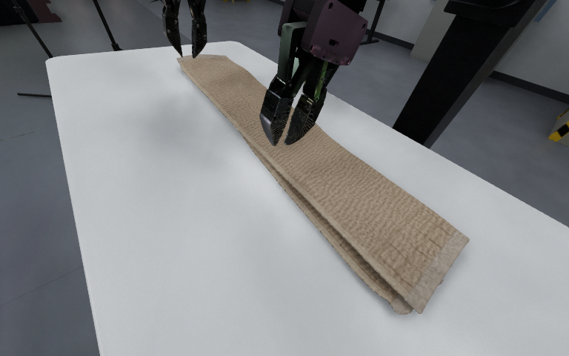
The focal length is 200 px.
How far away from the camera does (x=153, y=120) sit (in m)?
0.422

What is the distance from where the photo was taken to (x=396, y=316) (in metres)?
0.225

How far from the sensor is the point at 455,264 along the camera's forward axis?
0.273 metres

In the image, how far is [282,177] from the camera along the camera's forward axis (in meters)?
0.342

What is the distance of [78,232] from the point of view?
0.825 feet

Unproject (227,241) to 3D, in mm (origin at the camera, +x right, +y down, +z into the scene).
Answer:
(-74, 81, 263)

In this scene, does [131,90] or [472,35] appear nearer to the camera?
[131,90]

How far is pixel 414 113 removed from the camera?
32.60 inches

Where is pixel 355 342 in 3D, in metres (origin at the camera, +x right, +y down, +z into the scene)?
(0.072, 0.165, 0.205)

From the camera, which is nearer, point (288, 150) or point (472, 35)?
point (288, 150)

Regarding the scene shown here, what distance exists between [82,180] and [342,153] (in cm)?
42.3

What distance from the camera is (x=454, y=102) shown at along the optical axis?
72.2 cm

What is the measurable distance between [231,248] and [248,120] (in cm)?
27.2

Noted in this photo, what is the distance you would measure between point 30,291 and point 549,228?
163.3cm

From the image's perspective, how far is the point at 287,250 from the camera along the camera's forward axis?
0.263 m

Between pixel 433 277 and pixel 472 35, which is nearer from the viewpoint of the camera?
pixel 433 277

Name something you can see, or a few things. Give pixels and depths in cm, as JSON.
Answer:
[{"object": "long brown towel", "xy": [403, 271], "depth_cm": 24.3}]

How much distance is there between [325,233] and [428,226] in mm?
150
